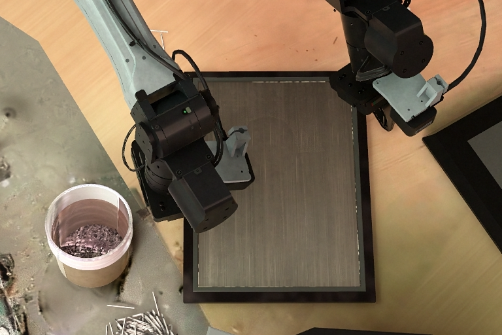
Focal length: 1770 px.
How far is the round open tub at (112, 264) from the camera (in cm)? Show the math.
Physical span ≈ 12.4 cm
Edges: (88, 184), (88, 287)
Apparent span = 287 - 184 = 103 px
Distance from the camera = focal length × physical span / apparent span = 1770 × 12.4 / 103 = 213.1 cm
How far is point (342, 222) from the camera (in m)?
2.132
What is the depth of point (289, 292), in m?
2.088
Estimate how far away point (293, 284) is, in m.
2.094
